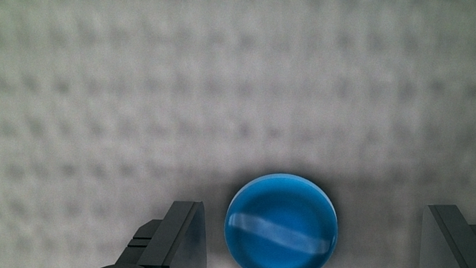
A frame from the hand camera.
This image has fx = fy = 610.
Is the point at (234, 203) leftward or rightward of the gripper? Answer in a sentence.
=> The point at (234, 203) lies to the gripper's left.
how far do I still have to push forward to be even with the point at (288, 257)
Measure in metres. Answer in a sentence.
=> The forward offset of the point at (288, 257) from the gripper's fingertips along the approach axis is 0.008 metres.
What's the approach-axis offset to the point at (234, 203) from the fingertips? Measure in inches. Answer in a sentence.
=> In the pointing direction, the distance still to close between the jaws and the point at (234, 203) is 0.4 inches.
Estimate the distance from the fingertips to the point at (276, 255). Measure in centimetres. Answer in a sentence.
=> From the fingertips, the distance to the point at (276, 255) comes to 1.4 centimetres.
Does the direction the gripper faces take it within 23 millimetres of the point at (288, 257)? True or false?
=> true
